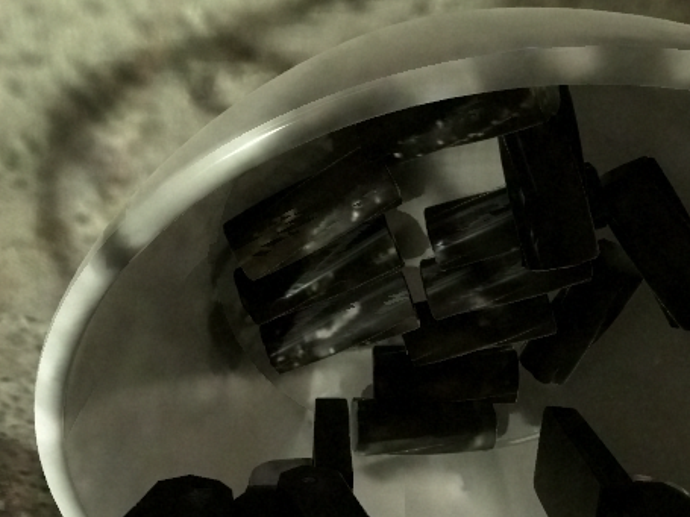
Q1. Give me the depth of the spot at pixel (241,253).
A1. 15.3 centimeters

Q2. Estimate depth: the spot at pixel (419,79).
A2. 7.5 centimeters

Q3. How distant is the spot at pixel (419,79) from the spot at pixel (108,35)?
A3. 10.2 centimeters

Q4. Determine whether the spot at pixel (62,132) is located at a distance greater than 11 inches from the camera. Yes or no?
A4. No

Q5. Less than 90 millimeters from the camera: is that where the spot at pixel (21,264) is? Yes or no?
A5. No

